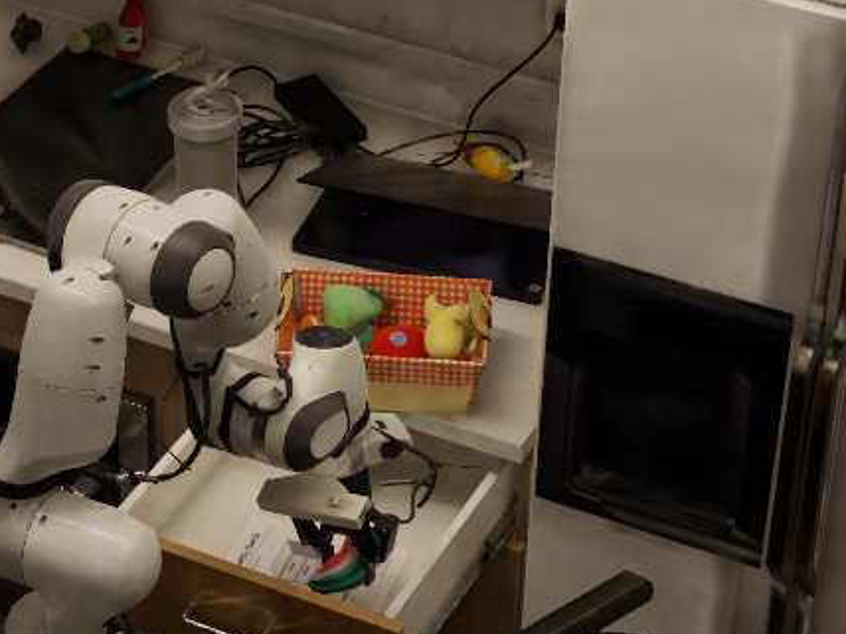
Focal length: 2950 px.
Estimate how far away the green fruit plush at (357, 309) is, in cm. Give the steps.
Physical size ≈ 7.7 cm
Endpoints: (322, 304), (381, 313)
Size in the image = √((381 − 322)² + (313 − 304)²) = 60 px
Distance from the camera = focal length × physical size / size in the image = 2950 × 7.7 / 60 = 378.6 cm
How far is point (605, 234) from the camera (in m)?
3.208
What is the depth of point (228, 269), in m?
3.043
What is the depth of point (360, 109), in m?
4.251
